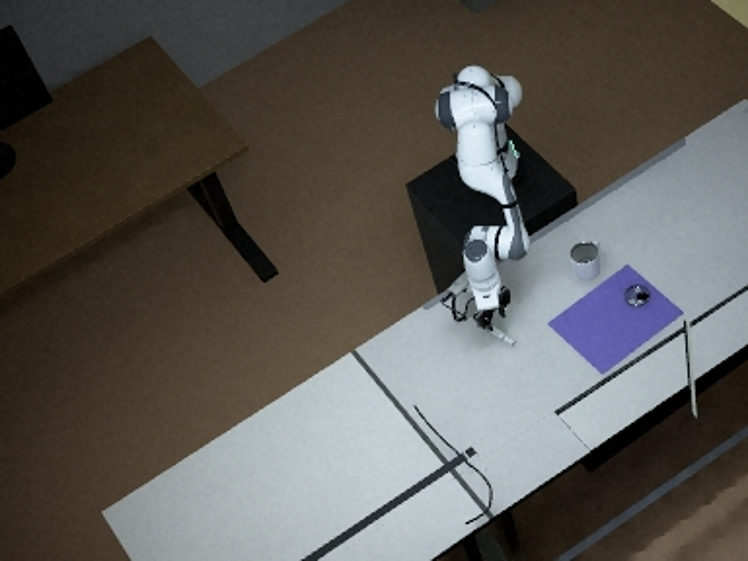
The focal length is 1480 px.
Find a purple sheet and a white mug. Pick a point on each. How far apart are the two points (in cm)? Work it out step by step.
Purple sheet: pixel (583, 328), depth ≈ 449.2 cm
White mug: pixel (583, 263), depth ≈ 452.4 cm
Offset across the image ≈ 19.5 cm
Depth offset = 452.4 - 449.2 = 3.2 cm
Total distance = √(offset across the image² + depth offset²) = √(19.5² + 3.2²) = 19.8 cm
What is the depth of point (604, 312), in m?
4.516
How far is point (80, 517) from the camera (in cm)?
515.5
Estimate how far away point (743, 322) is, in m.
4.426
